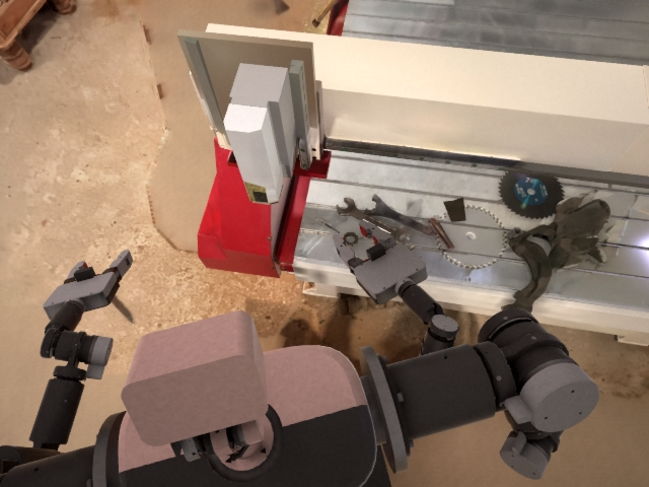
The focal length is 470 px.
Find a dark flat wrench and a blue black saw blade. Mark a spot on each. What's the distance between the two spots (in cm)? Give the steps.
Dark flat wrench: at (387, 211), depth ≈ 137.0 cm
Blue black saw blade: at (519, 205), depth ≈ 136.4 cm
Difference across the image ≈ 38.0 cm
Depth difference = 137.0 - 136.4 = 0.6 cm
Distance = sqrt(difference across the image^2 + depth difference^2) = sqrt(38.0^2 + 0.6^2) = 38.0 cm
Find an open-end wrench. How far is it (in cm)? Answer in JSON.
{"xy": [351, 205], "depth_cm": 137.5}
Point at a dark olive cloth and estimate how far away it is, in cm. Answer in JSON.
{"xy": [570, 232], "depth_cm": 127.1}
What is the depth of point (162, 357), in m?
0.391
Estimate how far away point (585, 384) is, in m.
0.582
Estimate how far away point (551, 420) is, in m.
0.605
